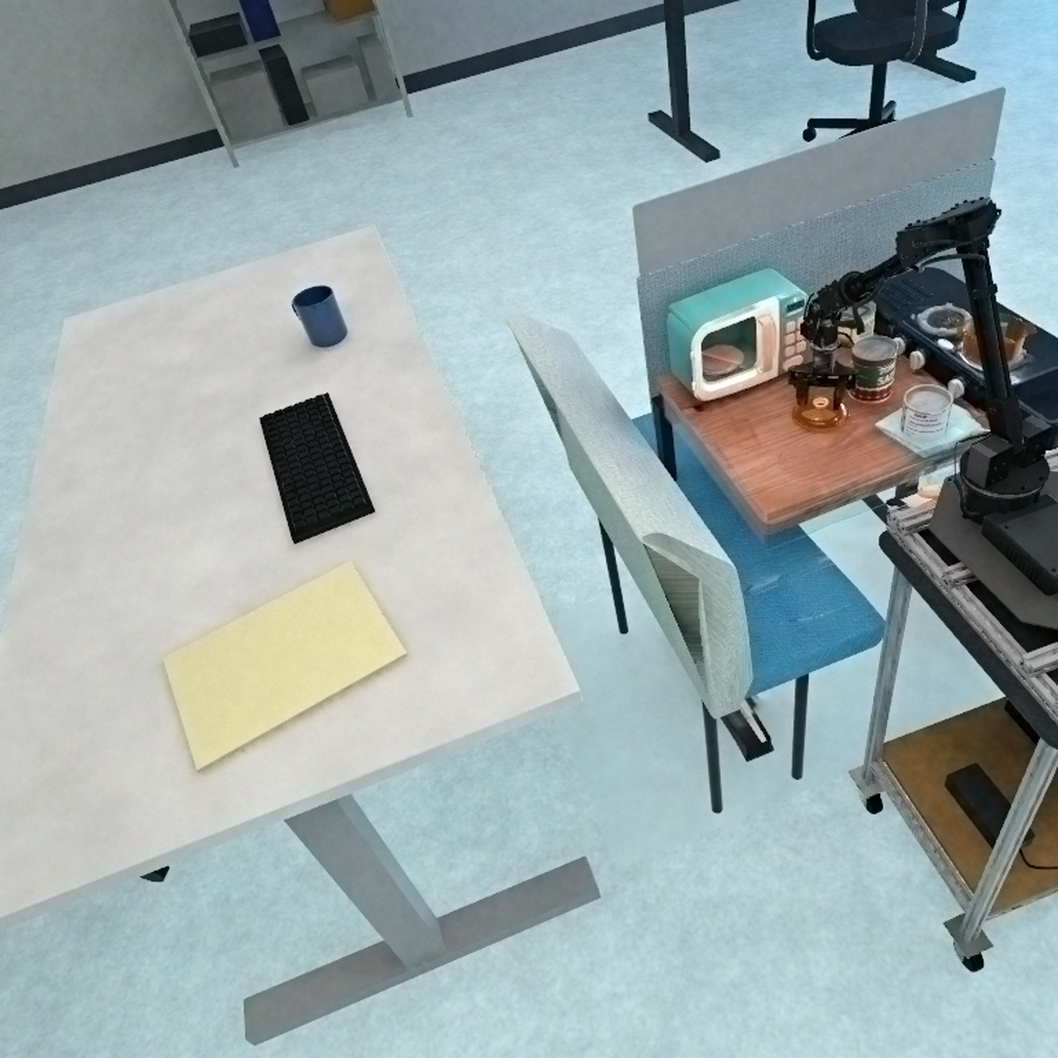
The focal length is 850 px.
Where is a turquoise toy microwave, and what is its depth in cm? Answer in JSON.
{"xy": [740, 347], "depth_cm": 137.4}
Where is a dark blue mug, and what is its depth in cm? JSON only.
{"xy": [314, 316], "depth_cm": 164.2}
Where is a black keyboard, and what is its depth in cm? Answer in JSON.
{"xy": [325, 503], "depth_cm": 132.9}
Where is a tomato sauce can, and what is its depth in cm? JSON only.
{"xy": [875, 372], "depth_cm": 131.5}
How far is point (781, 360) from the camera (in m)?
1.413
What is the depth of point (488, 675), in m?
1.060
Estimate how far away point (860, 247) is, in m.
1.482
